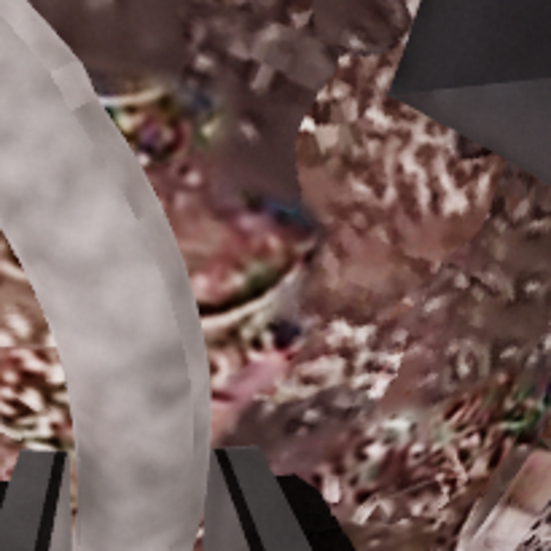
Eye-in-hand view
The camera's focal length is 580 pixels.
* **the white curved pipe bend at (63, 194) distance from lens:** 2.4 inches
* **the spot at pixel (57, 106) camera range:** 2.3 inches
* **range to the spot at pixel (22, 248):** 2.5 inches
